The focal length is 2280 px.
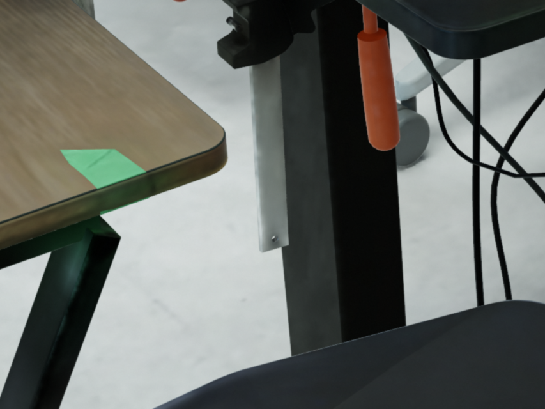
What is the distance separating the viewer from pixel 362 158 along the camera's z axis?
1.485 meters

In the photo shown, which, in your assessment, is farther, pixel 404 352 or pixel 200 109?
pixel 200 109

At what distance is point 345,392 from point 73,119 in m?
0.366

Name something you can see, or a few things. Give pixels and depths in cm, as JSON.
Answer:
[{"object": "clamp", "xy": [258, 34], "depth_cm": 127.1}]

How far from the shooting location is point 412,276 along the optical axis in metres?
2.227

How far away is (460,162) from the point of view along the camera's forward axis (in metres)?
2.403

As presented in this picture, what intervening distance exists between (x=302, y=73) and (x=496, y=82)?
110.6 cm

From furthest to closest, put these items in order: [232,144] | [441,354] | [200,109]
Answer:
1. [232,144]
2. [200,109]
3. [441,354]

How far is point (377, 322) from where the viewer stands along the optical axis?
1.554 m

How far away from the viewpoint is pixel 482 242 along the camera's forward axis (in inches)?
89.35

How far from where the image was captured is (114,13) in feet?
9.056

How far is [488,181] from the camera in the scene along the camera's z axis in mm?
2368

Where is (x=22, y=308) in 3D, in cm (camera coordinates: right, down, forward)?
(-24.5, 10.2, 223.0)

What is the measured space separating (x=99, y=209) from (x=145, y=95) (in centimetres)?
8.8

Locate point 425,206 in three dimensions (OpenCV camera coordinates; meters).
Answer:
(0.157, 0.002, 2.334)

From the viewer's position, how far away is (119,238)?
1.052 m

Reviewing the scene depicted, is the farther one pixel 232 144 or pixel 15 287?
pixel 232 144

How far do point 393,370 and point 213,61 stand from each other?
6.180ft
